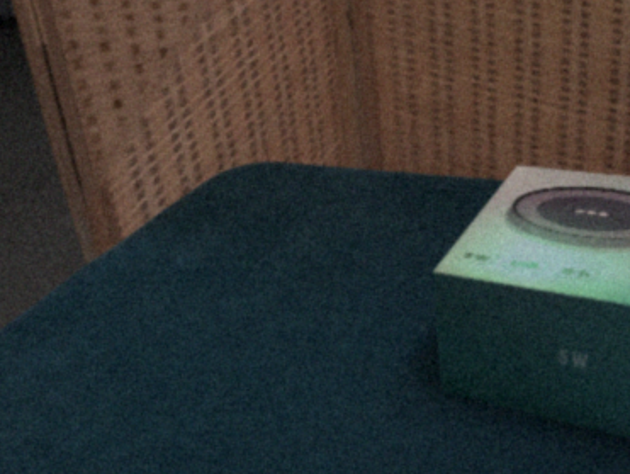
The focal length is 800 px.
Next: point (399,332) or the teal product box near (559,252), which is closer to the camera?
The teal product box near (559,252).
What is the distance between the camera and point (423,24)?
Approx. 99.8cm.
Between point (423,24) and the teal product box near (559,252), what's the distance?
Approx. 60.6cm.
Is point (150,306) nearer to the camera than point (617,148), or the other way round?
Point (150,306).
Please tell me the depth of point (595,2) as seen from the camera.
Approx. 92.4cm.
Length of the straight line joining point (595,2) and point (68,308)?
Approx. 68.1cm.
Tell me how far into the scene point (68,308) sits, measured from the camera.
Approx. 62.7cm.
how far apart point (150,306) and point (617,148)
Approx. 65.3cm.
